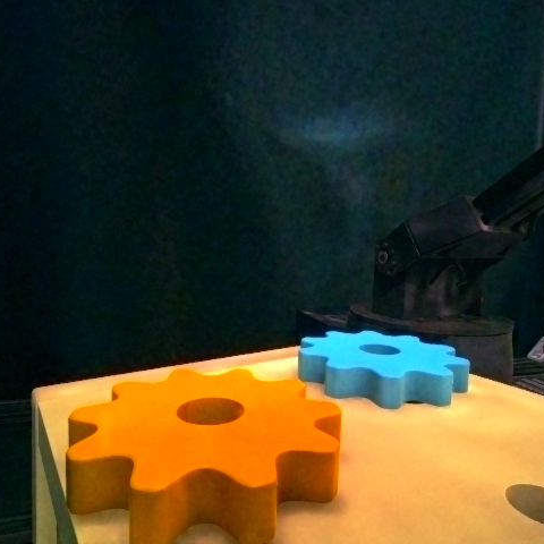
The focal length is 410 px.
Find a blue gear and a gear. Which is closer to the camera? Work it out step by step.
Blue gear: at (428, 381), depth ≈ 11.3 cm
Gear: at (213, 434), depth ≈ 7.3 cm
Comparison: 7.3 < 11.3
Closer: gear
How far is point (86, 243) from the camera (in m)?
0.387
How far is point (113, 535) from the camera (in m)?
0.061
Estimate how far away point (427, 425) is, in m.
0.100
